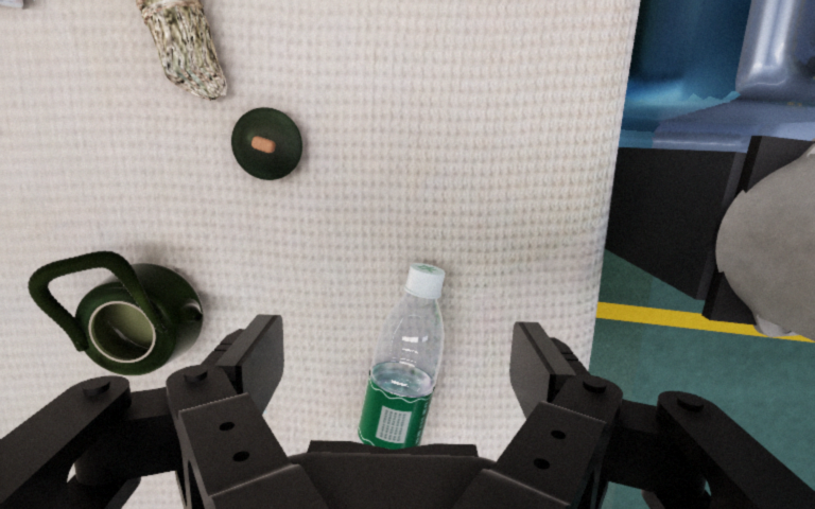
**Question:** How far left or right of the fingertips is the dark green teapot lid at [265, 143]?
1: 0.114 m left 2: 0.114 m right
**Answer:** 1

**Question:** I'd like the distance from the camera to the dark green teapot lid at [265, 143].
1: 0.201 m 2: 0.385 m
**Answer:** 2

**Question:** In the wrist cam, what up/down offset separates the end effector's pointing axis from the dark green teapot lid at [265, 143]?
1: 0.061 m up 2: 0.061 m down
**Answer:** 1

